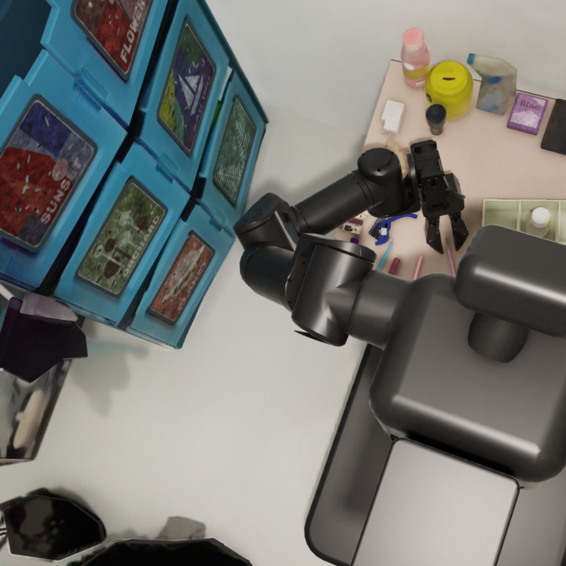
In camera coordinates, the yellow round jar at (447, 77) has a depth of 5.6 feet.
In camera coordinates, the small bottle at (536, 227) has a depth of 5.4 feet.
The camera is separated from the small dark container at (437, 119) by 5.6 feet.
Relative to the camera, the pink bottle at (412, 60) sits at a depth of 5.6 feet.
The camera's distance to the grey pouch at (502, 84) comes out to 5.6 feet.
